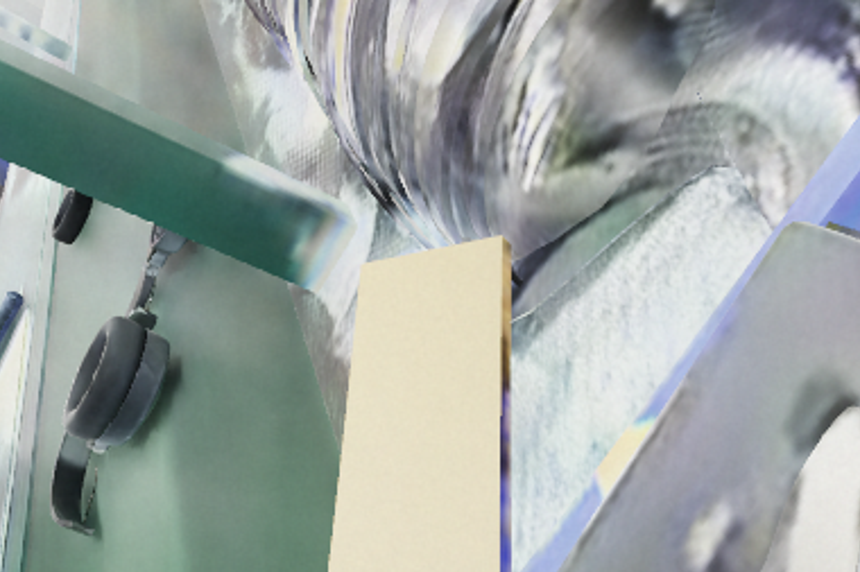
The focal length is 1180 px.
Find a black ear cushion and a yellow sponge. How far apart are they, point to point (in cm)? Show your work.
Black ear cushion: at (75, 209), depth ~ 154.7 cm
Yellow sponge: at (419, 335), depth ~ 11.8 cm
Difference across the image ~ 63.7 cm
Depth difference = 154.7 - 11.8 = 142.9 cm
Distance = sqrt(difference across the image**2 + depth difference**2) = sqrt(63.7**2 + 142.9**2) = 156.5 cm
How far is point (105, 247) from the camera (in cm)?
136.3
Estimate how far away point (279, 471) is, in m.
0.640
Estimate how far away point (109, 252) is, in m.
1.327
